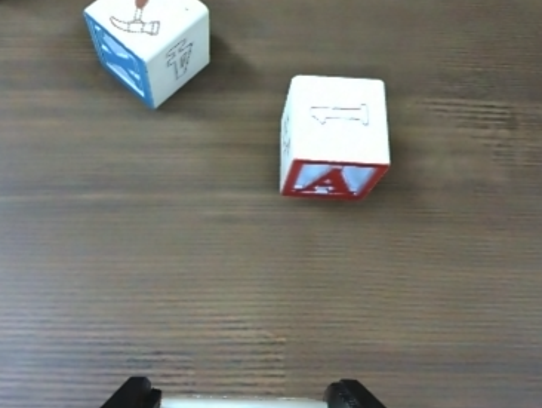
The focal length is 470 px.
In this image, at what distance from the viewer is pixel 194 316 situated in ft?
0.492

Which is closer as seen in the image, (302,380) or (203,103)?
(302,380)

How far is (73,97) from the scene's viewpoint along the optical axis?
0.173 meters

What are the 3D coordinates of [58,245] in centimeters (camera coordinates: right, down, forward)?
(-7.2, 1.4, 15.3)

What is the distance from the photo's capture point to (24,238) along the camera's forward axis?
5.99 inches

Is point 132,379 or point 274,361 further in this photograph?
point 274,361

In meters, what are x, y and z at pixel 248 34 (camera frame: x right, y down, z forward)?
(-0.010, -0.068, 0.193)

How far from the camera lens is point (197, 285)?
0.154 metres

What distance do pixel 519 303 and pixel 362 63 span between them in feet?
0.342

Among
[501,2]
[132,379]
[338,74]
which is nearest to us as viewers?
[132,379]

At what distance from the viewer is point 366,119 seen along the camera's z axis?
14.9 cm

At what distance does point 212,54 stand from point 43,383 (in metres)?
0.133

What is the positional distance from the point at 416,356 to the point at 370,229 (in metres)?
0.044

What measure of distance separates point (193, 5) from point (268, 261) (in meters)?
0.090

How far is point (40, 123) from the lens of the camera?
0.168 meters

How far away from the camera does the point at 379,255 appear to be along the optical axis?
0.165m

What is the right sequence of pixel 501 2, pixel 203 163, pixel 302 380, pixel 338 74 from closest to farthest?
pixel 302 380 → pixel 203 163 → pixel 338 74 → pixel 501 2

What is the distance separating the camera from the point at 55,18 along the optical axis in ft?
0.608

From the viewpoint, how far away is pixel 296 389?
14.6 cm

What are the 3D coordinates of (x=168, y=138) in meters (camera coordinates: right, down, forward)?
(-0.038, -0.024, 0.172)

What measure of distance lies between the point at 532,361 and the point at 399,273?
0.048 metres

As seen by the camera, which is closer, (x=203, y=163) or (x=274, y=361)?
(x=274, y=361)

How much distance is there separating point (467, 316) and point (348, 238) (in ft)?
0.149
